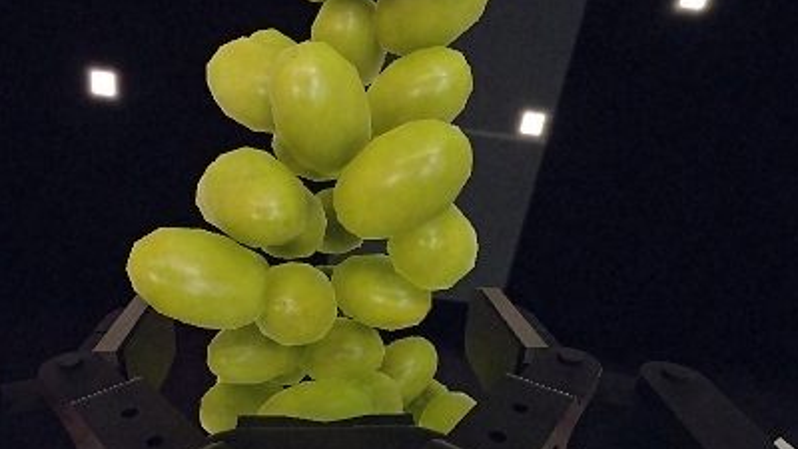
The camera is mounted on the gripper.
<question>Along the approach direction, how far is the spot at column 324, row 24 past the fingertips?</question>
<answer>0.2 in.</answer>
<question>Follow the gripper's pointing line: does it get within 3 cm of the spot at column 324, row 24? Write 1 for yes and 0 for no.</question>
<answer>0</answer>
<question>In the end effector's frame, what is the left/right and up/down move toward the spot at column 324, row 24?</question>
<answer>Right: 0.1 in / up: 3.0 in.</answer>
